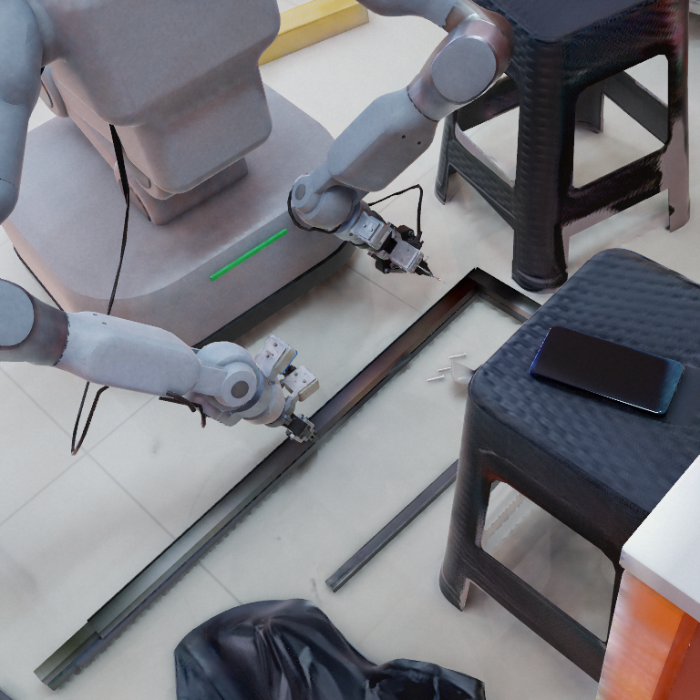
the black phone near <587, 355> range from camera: 0.97 meters
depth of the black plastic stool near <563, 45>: 1.36 meters
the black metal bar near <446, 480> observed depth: 1.47 meters
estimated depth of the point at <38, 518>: 1.55 meters
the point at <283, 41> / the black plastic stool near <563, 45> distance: 1.06 meters
